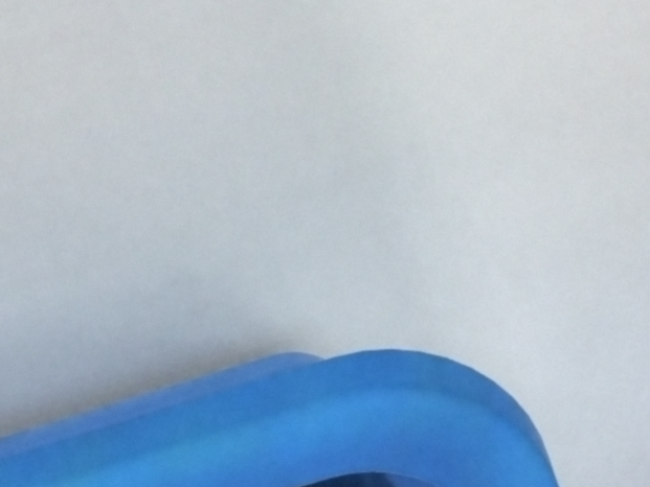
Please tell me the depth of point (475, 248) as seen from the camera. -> Around 8.1 in.
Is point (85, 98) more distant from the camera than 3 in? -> yes
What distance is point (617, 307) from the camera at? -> It's 8.5 in away.
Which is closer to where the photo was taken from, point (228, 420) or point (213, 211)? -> Point (228, 420).
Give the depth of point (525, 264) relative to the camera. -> Looks like 8.2 in.
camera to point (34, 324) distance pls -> Around 7.8 in.
